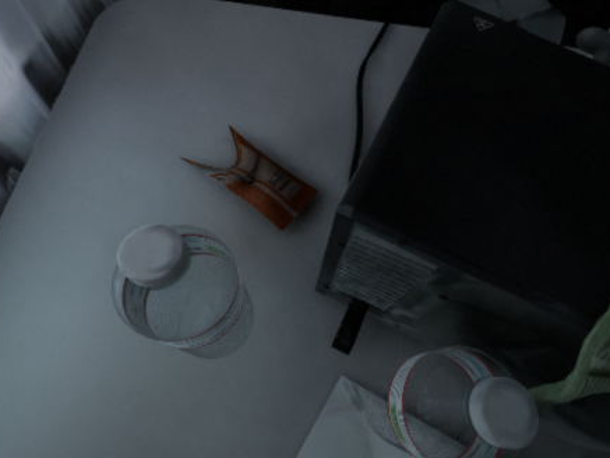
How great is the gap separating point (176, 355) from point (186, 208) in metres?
0.139

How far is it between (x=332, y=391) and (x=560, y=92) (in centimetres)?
29.8

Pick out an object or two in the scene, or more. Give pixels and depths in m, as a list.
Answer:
- snack bag (254, 172): 0.397 m
- black cord (384, 27): 0.512 m

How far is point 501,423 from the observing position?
15.4cm

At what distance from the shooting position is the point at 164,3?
517 millimetres

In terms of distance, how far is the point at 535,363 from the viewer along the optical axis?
20.9cm

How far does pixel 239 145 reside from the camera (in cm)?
41.3

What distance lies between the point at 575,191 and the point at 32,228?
1.480 feet

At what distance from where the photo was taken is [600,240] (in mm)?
177

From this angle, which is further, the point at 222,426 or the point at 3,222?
the point at 3,222

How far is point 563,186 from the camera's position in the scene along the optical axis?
7.43 inches

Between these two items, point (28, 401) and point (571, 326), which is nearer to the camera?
point (571, 326)

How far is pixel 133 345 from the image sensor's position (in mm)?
352

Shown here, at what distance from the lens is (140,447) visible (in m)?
0.325

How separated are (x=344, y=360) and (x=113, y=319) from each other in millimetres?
205

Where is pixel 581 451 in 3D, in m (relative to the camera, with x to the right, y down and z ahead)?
(0.253, 0.201, 0.323)

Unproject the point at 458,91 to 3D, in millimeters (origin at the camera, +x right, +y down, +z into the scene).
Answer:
(98, -87, 213)

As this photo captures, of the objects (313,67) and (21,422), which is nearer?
(21,422)
